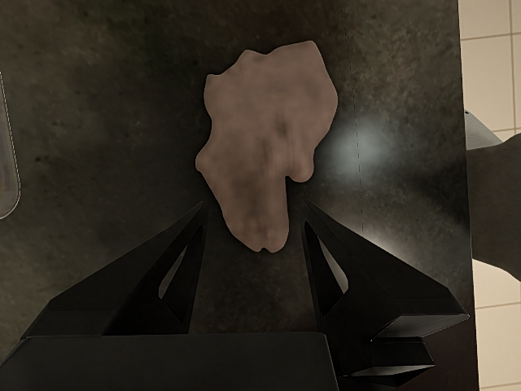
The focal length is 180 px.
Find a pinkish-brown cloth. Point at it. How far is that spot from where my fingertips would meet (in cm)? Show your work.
Where the fingertips would meet: at (253, 206), depth ~ 11.9 cm
Pinkish-brown cloth: at (283, 125), depth ~ 17.4 cm
Ahead = object depth - fingertip depth = 17.4 - 11.9 = 5.5 cm
Right of the fingertips ~ 2.7 cm
Down from the fingertips ~ -7.5 cm
Total distance = sqrt(ahead**2 + right**2 + down**2) = sqrt(5.5**2 + 2.7**2 + (-7.5)**2) = 9.7 cm
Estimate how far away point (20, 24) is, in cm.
18.5
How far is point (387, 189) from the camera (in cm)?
20.2
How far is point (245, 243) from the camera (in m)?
0.191
